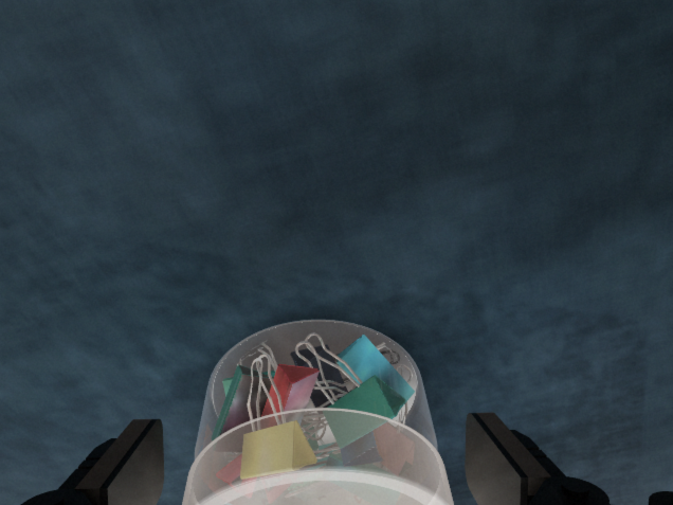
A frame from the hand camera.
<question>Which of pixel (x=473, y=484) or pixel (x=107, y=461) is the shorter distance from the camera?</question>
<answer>pixel (x=107, y=461)</answer>
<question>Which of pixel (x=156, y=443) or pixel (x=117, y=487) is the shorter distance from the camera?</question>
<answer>pixel (x=117, y=487)</answer>
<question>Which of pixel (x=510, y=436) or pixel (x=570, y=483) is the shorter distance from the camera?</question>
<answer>pixel (x=570, y=483)</answer>
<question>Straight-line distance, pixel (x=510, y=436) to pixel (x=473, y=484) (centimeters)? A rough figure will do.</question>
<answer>2 centimetres</answer>
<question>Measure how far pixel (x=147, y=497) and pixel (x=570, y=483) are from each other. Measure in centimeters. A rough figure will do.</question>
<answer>10 centimetres</answer>
